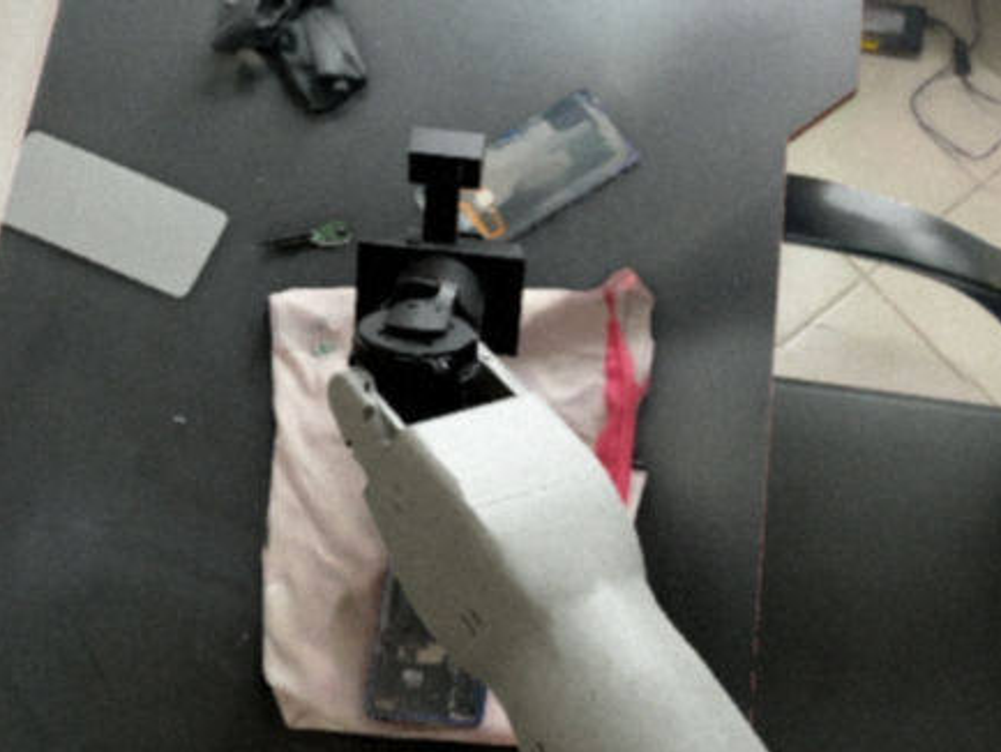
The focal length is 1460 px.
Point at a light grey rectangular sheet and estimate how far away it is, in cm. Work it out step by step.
Position in the image: (65, 192)
Endpoints: (9, 172), (207, 256)
Size in the image = √((207 - 9)² + (256 - 172)²) = 215 px
Actual size ≈ 15.7 cm
Depth = focal length × actual size / size in the image = 1460 × 15.7 / 215 = 106.6 cm
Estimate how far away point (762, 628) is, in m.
1.273
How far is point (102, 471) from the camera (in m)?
0.973
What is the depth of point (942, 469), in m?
1.330
